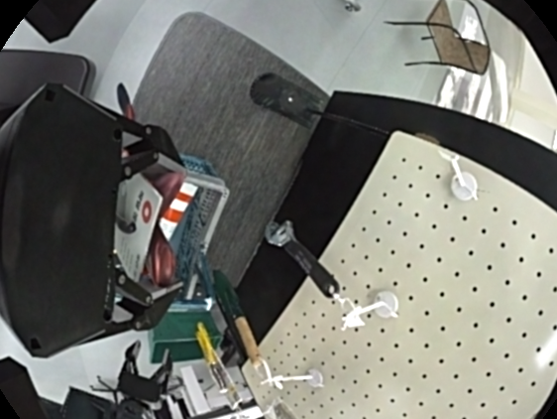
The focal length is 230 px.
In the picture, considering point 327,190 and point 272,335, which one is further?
point 327,190

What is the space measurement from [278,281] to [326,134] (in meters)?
0.372

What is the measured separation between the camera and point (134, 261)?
132 millimetres

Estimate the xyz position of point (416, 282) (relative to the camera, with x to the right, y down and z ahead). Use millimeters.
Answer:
(168, 87, 228)

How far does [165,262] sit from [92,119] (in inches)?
4.27

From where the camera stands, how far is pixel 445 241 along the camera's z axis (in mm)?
212

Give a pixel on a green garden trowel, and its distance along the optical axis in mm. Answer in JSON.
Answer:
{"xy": [226, 296], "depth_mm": 396}

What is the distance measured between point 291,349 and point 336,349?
0.101 m

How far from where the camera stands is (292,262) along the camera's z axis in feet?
1.669

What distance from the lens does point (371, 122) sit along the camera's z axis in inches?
16.00

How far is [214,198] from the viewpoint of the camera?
377mm

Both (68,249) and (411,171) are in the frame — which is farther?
(411,171)

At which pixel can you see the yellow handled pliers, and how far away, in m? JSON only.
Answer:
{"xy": [212, 358], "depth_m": 0.393}

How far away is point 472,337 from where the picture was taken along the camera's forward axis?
0.152 meters

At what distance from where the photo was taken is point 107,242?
66 mm

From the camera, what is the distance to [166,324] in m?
1.408

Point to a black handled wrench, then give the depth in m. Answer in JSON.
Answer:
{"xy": [304, 260], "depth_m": 0.267}

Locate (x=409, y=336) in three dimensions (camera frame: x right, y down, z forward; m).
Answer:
(0.160, 0.152, 0.212)

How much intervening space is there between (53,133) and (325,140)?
51.8 cm

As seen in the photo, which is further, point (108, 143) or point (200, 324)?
point (200, 324)
